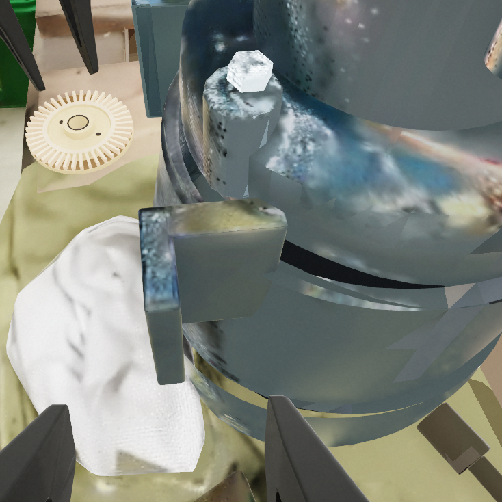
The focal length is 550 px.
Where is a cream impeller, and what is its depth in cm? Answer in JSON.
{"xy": [99, 150], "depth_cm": 30.1}
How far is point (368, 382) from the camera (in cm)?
17.1
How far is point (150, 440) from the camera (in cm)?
20.4
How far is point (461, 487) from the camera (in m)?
0.213
